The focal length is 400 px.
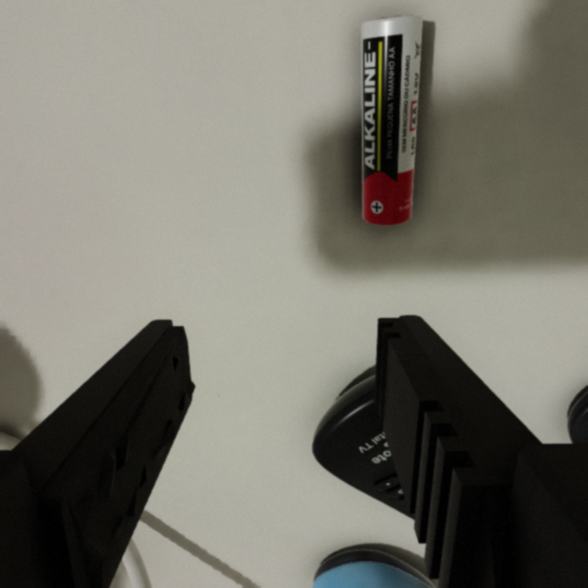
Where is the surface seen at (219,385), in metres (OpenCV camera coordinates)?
(-0.030, 0.036, 0.158)

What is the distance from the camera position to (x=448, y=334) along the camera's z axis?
0.492 feet

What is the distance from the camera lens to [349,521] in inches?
8.15

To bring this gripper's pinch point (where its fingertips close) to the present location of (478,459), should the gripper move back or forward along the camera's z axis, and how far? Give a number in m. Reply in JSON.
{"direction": "back", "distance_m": 0.035}

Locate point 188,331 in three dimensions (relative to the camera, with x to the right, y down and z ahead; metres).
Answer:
(-0.038, 0.014, 0.145)

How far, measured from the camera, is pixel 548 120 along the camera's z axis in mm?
114

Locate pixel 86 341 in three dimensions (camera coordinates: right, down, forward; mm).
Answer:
(-75, 17, 145)

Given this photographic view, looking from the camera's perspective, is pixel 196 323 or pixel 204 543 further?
pixel 204 543

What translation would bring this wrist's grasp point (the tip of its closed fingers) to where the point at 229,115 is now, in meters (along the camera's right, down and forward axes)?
(-0.017, -0.061, 0.040)

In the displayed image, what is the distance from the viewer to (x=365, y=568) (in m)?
0.206

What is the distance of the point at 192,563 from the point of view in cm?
22.1

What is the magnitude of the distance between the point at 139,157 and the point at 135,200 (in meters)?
0.013

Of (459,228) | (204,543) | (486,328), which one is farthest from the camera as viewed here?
(204,543)

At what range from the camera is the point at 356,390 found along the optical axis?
0.470 feet

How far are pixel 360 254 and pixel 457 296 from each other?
40 mm

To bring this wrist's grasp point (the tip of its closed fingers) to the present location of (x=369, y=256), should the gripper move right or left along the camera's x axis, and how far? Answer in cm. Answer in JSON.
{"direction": "right", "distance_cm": 2.7}

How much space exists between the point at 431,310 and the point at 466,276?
17 millimetres

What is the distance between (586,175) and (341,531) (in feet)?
0.643

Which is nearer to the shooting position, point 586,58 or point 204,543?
point 586,58

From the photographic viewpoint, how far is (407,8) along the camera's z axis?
9.9 centimetres

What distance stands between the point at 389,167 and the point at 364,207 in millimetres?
14

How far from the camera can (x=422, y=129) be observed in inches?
4.47

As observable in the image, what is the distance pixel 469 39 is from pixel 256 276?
8.9cm

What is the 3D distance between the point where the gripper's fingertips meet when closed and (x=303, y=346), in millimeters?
81

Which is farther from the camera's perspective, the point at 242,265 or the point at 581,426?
the point at 581,426

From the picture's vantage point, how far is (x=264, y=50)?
103 mm

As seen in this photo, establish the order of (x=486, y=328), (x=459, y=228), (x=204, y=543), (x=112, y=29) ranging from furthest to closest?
(x=204, y=543)
(x=486, y=328)
(x=459, y=228)
(x=112, y=29)
